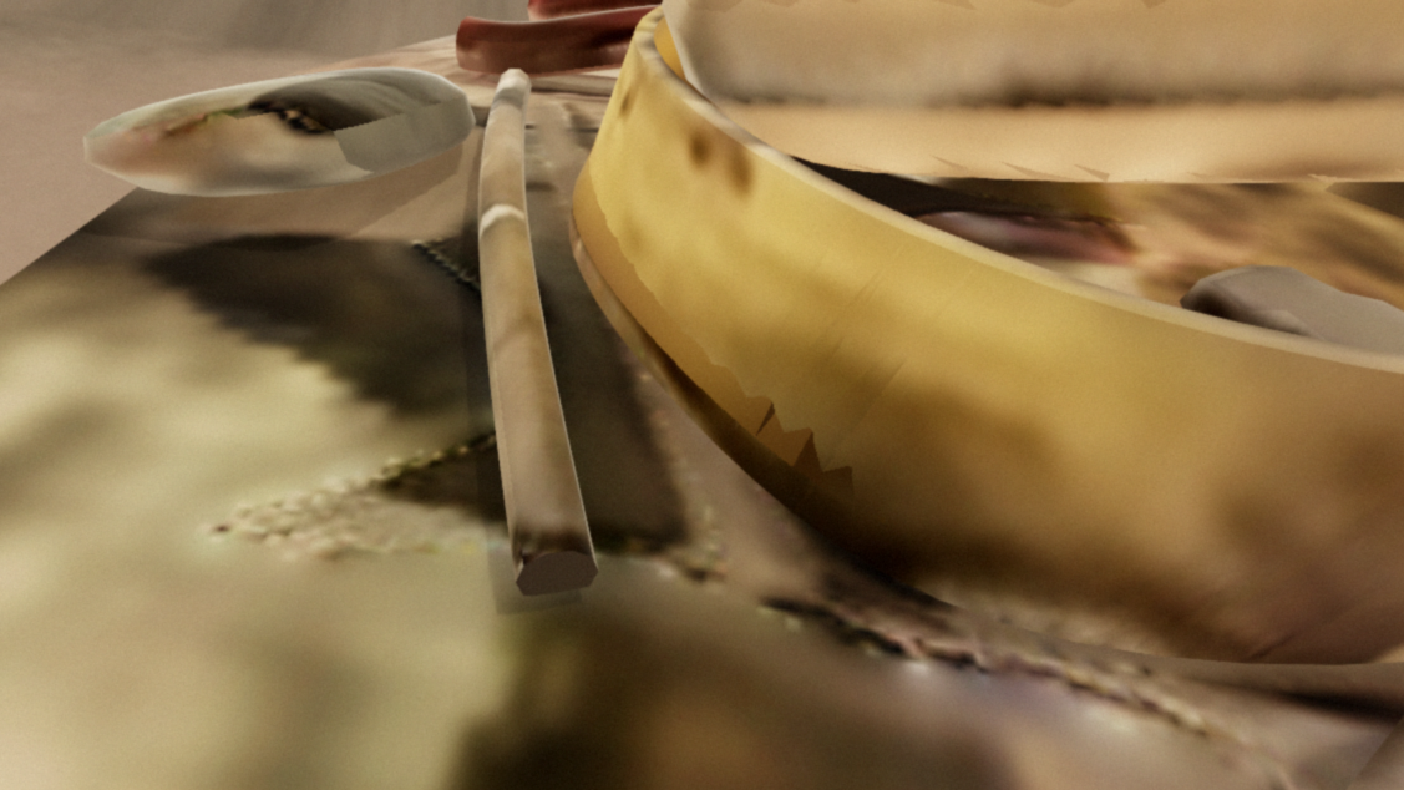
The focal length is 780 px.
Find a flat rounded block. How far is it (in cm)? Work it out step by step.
Location: (312, 147)
Opposite edges: (88, 163), (470, 108)
Size in the image = sqrt((470 - 88)^2 + (163 - 108)^2) = 386 px
True size ≈ 7.8 cm
Depth = focal length * true size / size in the image = 780 * 7.8 / 386 = 15.8 cm
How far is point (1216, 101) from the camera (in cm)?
9.9
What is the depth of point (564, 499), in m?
0.095
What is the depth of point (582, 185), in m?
0.162
